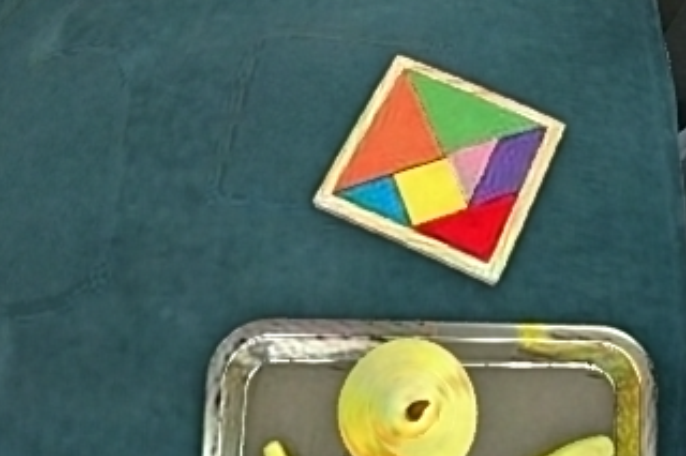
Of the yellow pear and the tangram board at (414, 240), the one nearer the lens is the yellow pear.
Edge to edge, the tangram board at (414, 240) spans 12.0 cm.
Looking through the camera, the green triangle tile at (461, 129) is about 36.2 cm away.
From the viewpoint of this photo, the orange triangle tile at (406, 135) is 36.1 cm away.
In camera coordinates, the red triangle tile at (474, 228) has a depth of 35.0 cm.
